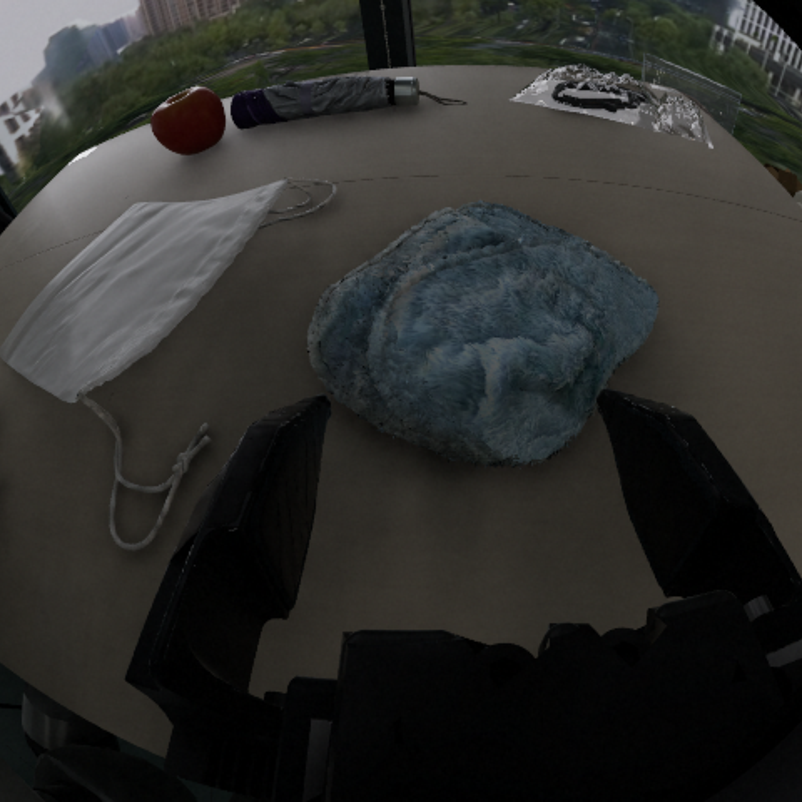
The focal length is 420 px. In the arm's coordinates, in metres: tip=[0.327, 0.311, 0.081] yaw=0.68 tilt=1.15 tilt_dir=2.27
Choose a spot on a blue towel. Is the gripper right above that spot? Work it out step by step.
Blue towel: pixel (510, 313)
Spot straight below the gripper: (463, 497)
Error right in the image ≈ 0.024 m
Error up in the image ≈ 0.066 m
Image right, in the arm's axes = (cos(yaw), sin(yaw)) = (cos(0.68), sin(0.68)) = (0.778, 0.629)
Image up, in the arm's axes = (-sin(yaw), cos(yaw)) = (-0.629, 0.778)
Move = error right × image right + error up × image up = 0.024 × (0.778, 0.629) + 0.066 × (-0.629, 0.778) = (-0.023, 0.066) m
Goal = tip + move = (0.327, 0.311) + (-0.023, 0.066) = (0.304, 0.377) m
Distance to move = √((-0.023)² + 0.066²) = 0.070 m
Lined up (within 0.02 m)? 0.070 ≥ 0.02, so no
